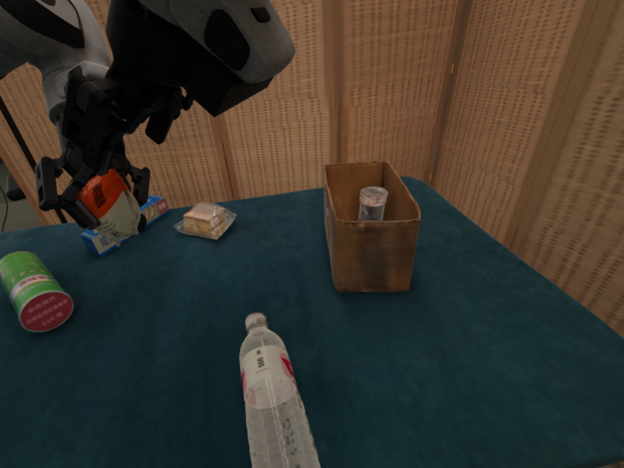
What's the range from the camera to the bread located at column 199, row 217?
About 678 millimeters from the camera.
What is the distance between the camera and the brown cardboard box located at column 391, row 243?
Close to 466 millimeters.
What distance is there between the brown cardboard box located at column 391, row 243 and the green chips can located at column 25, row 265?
My estimate is 641 millimeters.
